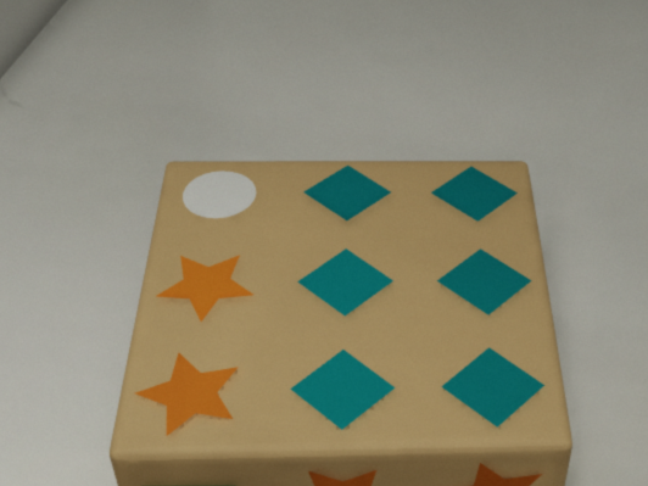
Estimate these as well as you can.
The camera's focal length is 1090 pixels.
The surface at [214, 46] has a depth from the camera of 30.6 centimeters.
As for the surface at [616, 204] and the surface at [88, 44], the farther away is the surface at [88, 44].
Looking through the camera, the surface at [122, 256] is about 24.4 centimeters away.
